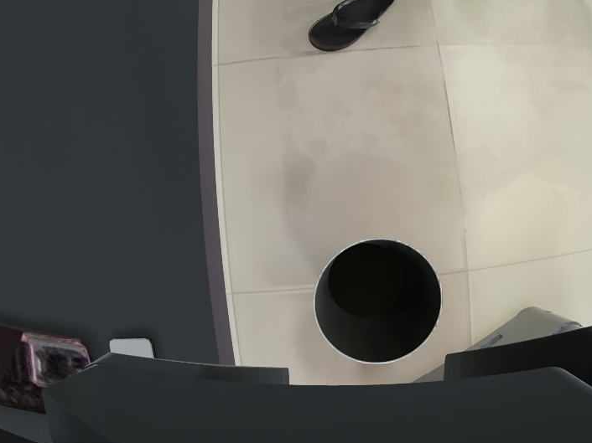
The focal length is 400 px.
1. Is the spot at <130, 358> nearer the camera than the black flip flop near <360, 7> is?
yes
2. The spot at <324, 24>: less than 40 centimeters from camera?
no
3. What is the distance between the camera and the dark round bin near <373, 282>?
roughly 98.4 centimeters
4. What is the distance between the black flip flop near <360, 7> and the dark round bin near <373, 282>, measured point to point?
roughly 73.4 centimeters
